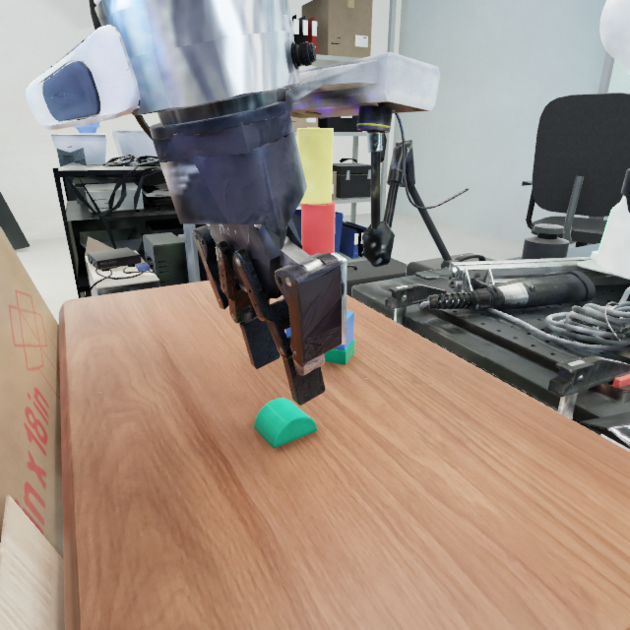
[INFO] distance to the green half round block seen at column 287, row 427 minus distance to point column 426, row 72: 0.083 m.
[INFO] distance to the green bar seen at column 339, row 358 minus distance to point column 359, row 585: 0.209 m.
[INFO] distance to point column 490, row 552 minus distance to point column 201, row 43: 0.049 m.
[INFO] distance to point column 47, row 379 minus distance to point column 211, row 509: 0.162 m.
[INFO] Distance (point column 426, row 72, the green bar seen at column 339, row 358): 0.258 m.
[INFO] point column 376, row 121 distance from viewpoint: 0.251 m.
